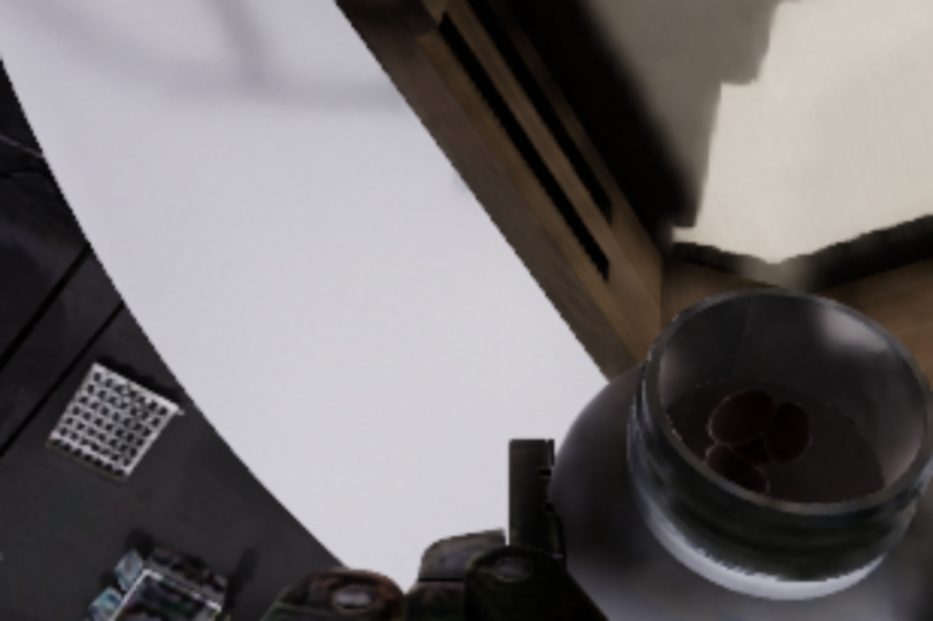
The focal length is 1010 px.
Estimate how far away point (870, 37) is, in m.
0.216
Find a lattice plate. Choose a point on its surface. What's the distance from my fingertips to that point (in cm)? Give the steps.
Where the fingertips would meet: at (709, 486), depth ~ 16.8 cm
Lattice plate: at (140, 401), depth ~ 200.3 cm
Ahead = object depth - fingertip depth = 200.3 - 16.8 = 183.5 cm
Right of the fingertips ~ -74.2 cm
Down from the fingertips ~ 18.7 cm
Total distance = sqrt(ahead**2 + right**2 + down**2) = sqrt(183.5**2 + (-74.2)**2 + 18.7**2) = 198.8 cm
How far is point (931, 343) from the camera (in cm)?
23.4
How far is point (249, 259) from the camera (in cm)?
28.9
